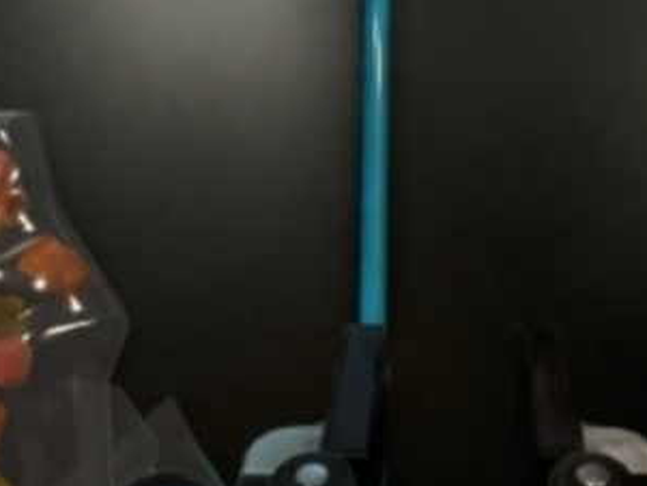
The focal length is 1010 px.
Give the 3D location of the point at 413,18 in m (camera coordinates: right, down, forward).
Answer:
(0.026, -0.066, 0.291)

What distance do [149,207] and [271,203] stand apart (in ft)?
0.11

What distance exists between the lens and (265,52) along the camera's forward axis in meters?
0.29

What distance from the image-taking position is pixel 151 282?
28.8 centimetres

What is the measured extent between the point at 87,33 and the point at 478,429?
0.16 metres

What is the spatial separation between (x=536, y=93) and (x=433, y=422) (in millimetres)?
97

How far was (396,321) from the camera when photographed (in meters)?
0.28

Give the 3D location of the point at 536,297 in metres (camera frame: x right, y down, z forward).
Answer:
(0.059, 0.015, 0.278)

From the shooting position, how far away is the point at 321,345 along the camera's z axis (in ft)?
0.92

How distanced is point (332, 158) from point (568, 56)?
75 mm

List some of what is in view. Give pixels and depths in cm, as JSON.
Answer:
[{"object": "blue straw", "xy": [370, 220], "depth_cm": 27.8}]

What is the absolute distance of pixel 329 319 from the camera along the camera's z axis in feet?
0.93

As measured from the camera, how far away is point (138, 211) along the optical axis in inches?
11.45

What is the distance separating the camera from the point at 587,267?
0.28 meters

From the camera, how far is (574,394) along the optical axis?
274mm
